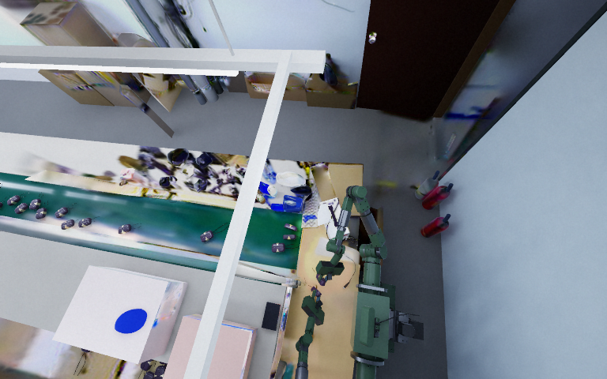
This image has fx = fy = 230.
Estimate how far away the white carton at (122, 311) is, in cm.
107.1
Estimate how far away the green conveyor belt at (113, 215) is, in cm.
205.4
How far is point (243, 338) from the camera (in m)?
1.01
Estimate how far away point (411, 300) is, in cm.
220.8
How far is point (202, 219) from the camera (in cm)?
193.0
